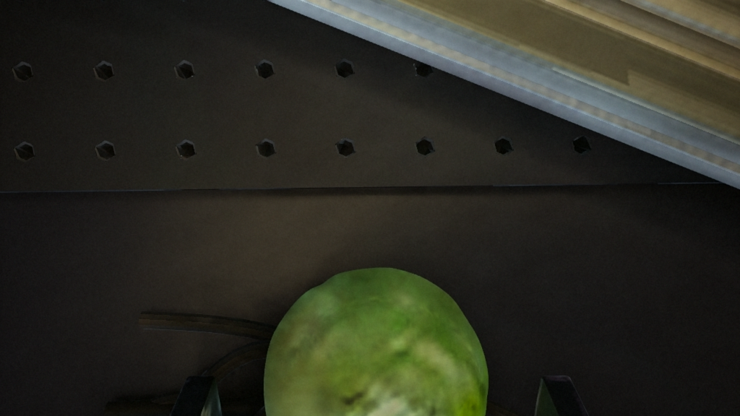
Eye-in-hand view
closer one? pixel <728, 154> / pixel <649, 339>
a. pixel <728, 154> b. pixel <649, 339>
a
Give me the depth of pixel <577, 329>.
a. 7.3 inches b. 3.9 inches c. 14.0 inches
a
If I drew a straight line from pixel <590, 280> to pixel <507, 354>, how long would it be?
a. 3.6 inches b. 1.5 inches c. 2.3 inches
b
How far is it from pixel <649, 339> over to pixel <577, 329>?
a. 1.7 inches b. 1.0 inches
b
